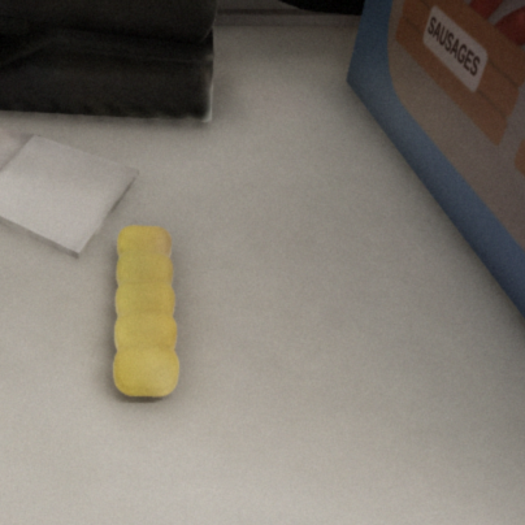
### Can I get the width of the yellow toy fry?
12 millimeters.

### What's the z-distance of the yellow toy fry from the camera?
A. 375 millimeters B. 173 millimeters
B.

